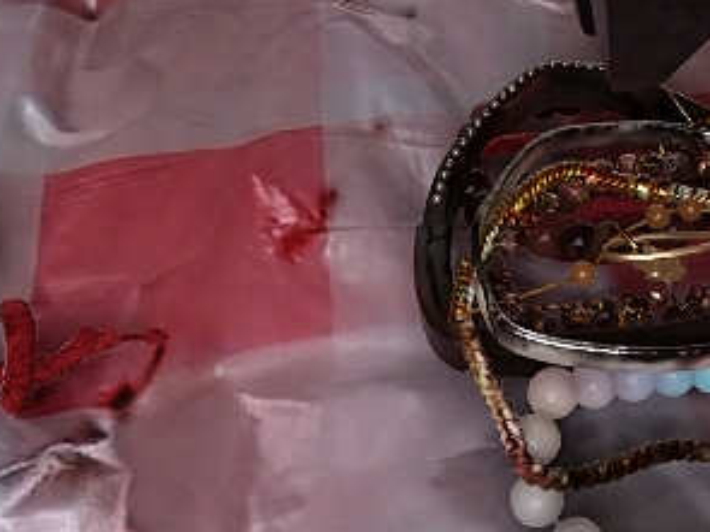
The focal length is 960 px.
Which lies at a shorter distance from the camera: point x=246, y=119 or the silver bangle seen at x=528, y=345?
Answer: silver bangle seen at x=528, y=345
Check: the braided bracelet seen at x=533, y=475 nearer than 370 millimetres to camera? Answer yes or no.
Answer: Yes
Which has the larger depth value, point x=590, y=278 or point x=172, y=234?
Answer: point x=172, y=234
